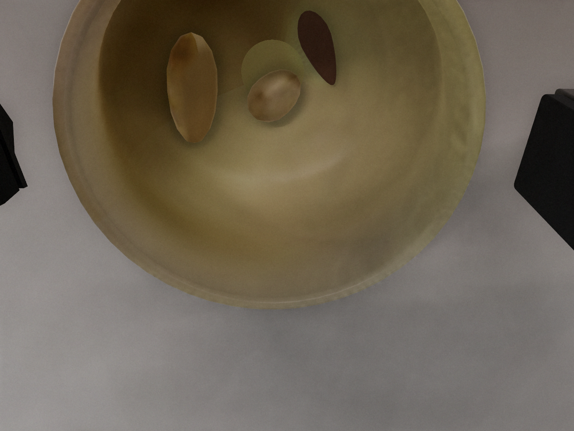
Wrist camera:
- estimated depth of the spot at pixel (108, 343): 174 mm
- distance camera to the dark brown seed near (322, 39): 110 mm
- extra camera distance the spot at pixel (54, 222) compared to the spot at pixel (150, 88): 33 mm
- depth of the light brown oval seed near (270, 93): 111 mm
